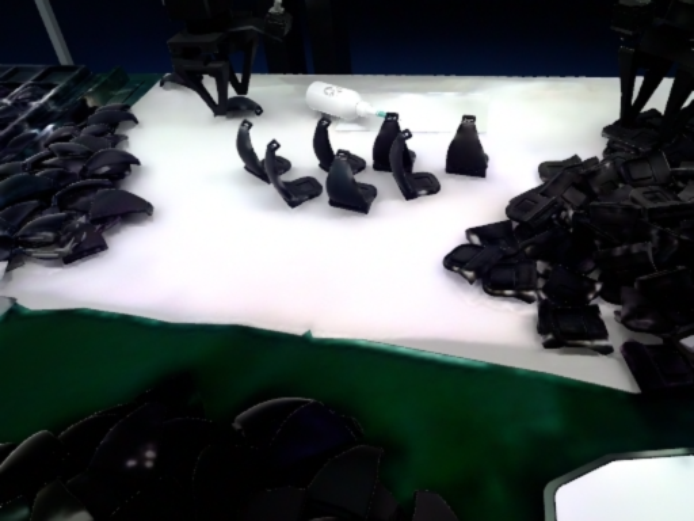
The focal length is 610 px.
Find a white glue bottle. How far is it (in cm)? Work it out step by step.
Position in the image: (343, 98)
Opposite edges: (330, 113), (337, 86)
Apparent size = √((337 - 330)² + (113 - 86)²) = 28 px
Actual size ≈ 3.4 cm
Depth = focal length × actual size / apparent size = 610 × 3.4 / 28 = 74.1 cm
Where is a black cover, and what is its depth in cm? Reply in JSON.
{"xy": [357, 478], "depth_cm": 36.1}
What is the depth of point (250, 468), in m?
0.369
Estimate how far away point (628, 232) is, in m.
0.500
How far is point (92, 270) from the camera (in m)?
0.573
